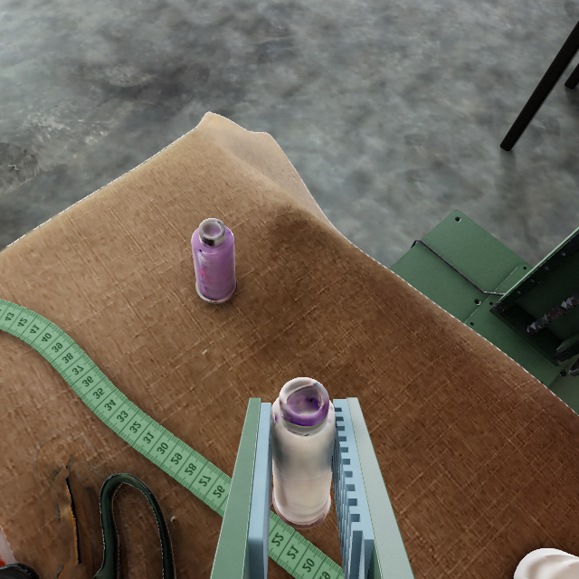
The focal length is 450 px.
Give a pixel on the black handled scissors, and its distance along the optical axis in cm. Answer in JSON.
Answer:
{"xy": [114, 479], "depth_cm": 23.5}

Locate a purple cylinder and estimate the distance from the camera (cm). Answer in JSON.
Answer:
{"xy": [223, 282], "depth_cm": 27.2}

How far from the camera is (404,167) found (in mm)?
1314

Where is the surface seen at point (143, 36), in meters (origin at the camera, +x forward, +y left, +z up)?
(1.526, 0.500, 0.865)

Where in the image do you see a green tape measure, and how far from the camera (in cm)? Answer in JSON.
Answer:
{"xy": [152, 447], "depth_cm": 25.2}

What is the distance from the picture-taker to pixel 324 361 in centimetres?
28.3

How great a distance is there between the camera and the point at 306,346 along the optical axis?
288mm

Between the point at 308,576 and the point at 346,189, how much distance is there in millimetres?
1136

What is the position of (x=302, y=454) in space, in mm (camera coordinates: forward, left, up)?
(122, -4, -45)

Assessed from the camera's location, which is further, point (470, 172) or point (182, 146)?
point (470, 172)

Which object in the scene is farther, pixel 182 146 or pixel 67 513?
pixel 182 146

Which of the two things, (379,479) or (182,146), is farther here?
(182,146)

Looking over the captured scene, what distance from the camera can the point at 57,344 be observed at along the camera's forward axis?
27.1cm

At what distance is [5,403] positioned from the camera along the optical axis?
258 millimetres

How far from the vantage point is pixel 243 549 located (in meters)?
0.087

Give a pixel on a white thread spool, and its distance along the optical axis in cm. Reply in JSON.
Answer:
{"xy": [301, 419], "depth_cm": 11.6}

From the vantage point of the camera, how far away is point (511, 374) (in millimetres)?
279

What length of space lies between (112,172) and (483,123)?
1138mm

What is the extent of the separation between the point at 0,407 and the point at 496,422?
0.290 meters

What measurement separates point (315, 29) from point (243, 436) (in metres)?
1.752

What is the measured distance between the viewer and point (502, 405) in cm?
27.1
